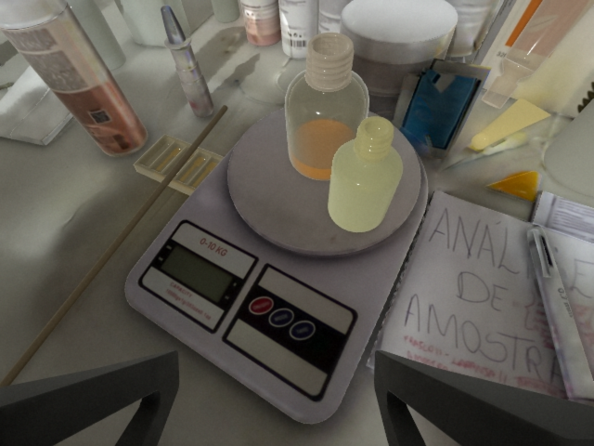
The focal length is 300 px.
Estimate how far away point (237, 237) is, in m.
0.215
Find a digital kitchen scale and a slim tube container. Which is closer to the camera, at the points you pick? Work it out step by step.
Digital kitchen scale: pixel (211, 289), depth ≈ 20.1 cm
Slim tube container: pixel (203, 97), depth ≈ 30.2 cm
Depths: 20.1 < 30.2
Closer: digital kitchen scale
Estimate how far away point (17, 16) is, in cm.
18.8
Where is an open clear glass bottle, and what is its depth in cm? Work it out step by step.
Location: (321, 95)
Opposite edges: (297, 170), (353, 44)
Size in the image = √((353 − 297)² + (170 − 44)²) = 138 px
Real size ≈ 8.7 cm
Depth = focal length × real size ÷ size in the image = 300 × 8.7 ÷ 138 = 18.9 cm
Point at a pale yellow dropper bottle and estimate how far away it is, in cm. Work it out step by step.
Location: (368, 180)
Opposite edges: (332, 159), (396, 187)
Size in the image = √((396 − 332)² + (187 − 159)²) = 70 px
Real size ≈ 3.9 cm
Depth = focal length × real size ÷ size in the image = 300 × 3.9 ÷ 70 = 16.7 cm
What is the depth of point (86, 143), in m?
0.310
